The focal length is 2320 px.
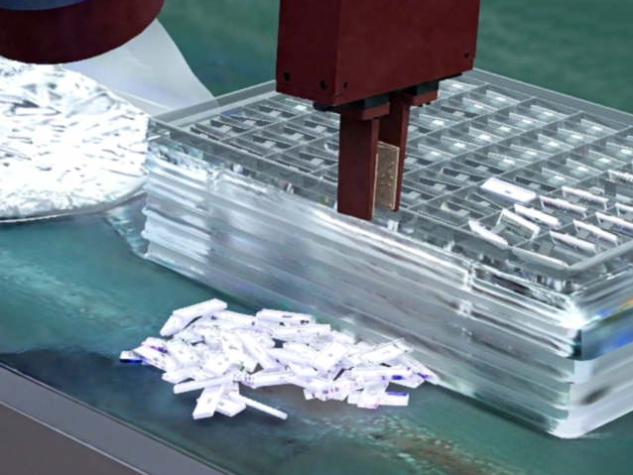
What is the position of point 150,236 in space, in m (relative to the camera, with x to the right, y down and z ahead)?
(-0.114, -0.001, 1.597)

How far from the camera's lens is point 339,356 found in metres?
1.415

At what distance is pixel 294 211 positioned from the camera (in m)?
1.483

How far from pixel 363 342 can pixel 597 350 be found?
182mm

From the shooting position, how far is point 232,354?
1.422m

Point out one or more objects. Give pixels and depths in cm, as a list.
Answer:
- small white plastic cover (372, 360): 141.3 cm
- white strip (338, 351): 142.3 cm

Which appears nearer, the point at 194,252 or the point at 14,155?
the point at 194,252

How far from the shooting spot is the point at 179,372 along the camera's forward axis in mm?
1433

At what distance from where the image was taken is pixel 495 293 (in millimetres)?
1369

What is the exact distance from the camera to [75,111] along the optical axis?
183.0 cm

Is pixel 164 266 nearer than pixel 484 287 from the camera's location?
No

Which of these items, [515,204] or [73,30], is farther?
[515,204]

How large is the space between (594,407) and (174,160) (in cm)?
35.8

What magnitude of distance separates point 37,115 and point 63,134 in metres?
0.045

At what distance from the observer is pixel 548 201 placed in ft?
4.718

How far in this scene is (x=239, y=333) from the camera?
56.57 inches

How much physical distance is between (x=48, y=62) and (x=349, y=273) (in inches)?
20.61

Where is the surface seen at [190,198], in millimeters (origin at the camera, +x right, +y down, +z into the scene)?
(-84, -26, 1556)
